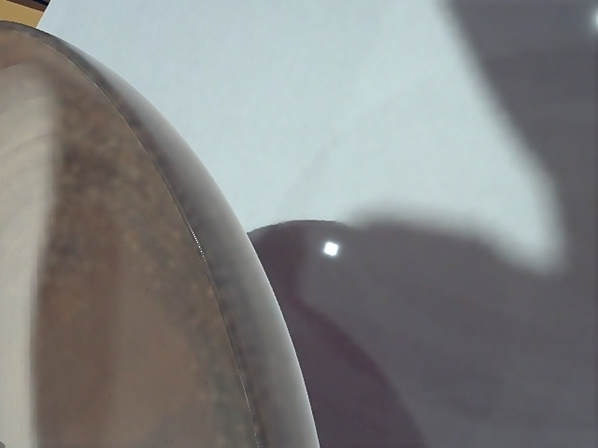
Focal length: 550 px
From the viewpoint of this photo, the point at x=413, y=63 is 178 mm away.
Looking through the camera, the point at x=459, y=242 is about 168 mm away.
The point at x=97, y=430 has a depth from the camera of 132 mm.
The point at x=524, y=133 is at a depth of 157 mm.
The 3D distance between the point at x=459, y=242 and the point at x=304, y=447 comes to 114 mm.
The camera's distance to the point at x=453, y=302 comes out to 169 mm.
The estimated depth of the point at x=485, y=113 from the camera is 164 mm.
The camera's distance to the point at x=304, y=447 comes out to 68 mm.
